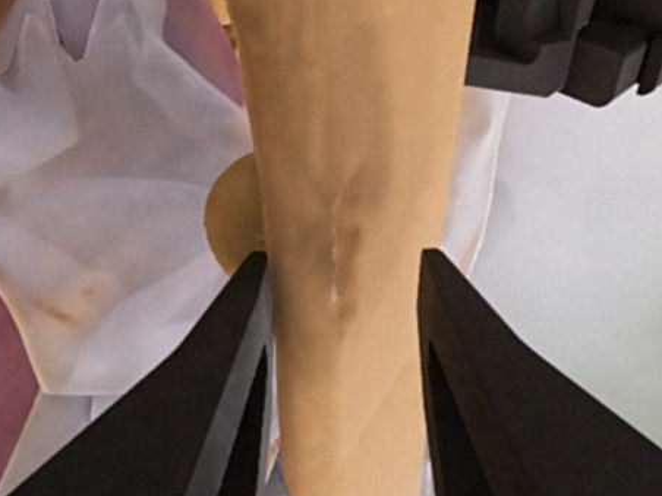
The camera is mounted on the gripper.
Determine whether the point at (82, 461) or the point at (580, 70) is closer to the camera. The point at (82, 461)
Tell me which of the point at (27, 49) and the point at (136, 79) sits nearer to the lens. The point at (27, 49)
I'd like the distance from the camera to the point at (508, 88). Around 220 millimetres
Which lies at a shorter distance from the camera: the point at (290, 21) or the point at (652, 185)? The point at (290, 21)
